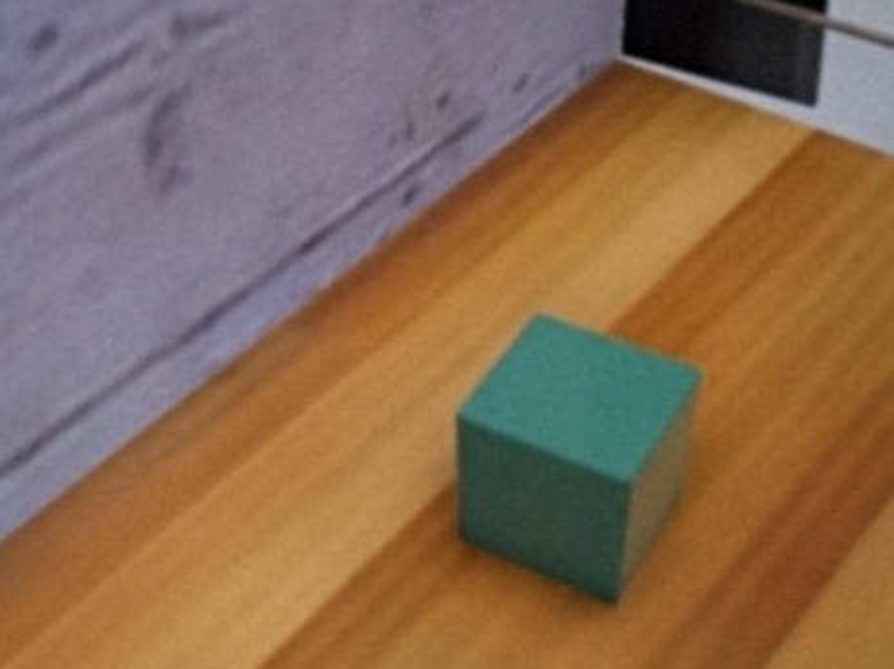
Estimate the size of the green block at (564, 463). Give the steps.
Real span ~ 3.9 cm
Edge pixels: (521, 565), (618, 339)
Span in pixels = sqrt((618 - 521)**2 + (565 - 339)**2) = 246 px
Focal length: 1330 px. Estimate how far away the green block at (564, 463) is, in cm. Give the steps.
Depth = focal length * real span / span in pixels = 1330 * 3.9 / 246 = 21.1 cm
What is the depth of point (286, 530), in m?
0.222
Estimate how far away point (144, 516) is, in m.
0.226
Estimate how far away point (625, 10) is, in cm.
31.1
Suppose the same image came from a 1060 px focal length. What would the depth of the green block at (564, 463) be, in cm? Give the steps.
Depth = focal length * real span / span in pixels = 1060 * 3.9 / 246 = 16.8 cm
